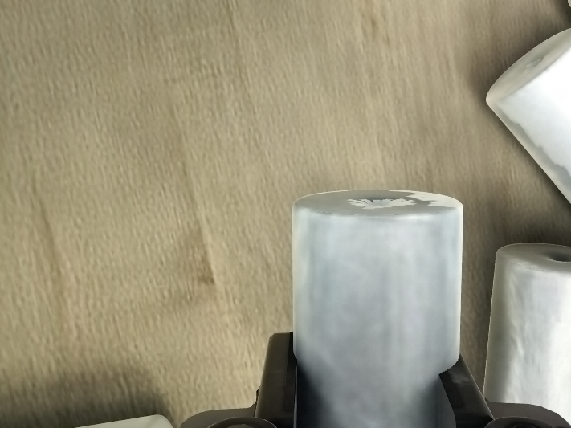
Would you say the surface at (504, 303) or the surface at (456, 218) is farther from the camera?

surface at (504, 303)

Let me know the depth of the surface at (408, 425). Measure in centimetres.

10.5

how much deeper in the frame is the surface at (330, 159) than the surface at (401, 365)
Measure in centimetres.

6.7

Say the depth of the surface at (216, 330). Measure in centimetres.

18.2

From where this photo was taken, how far away is the surface at (161, 407)? Measure in centimetres.

18.8

What's the 3D distance the surface at (408, 425) to the surface at (504, 303)? Measure in centimetres.

6.0

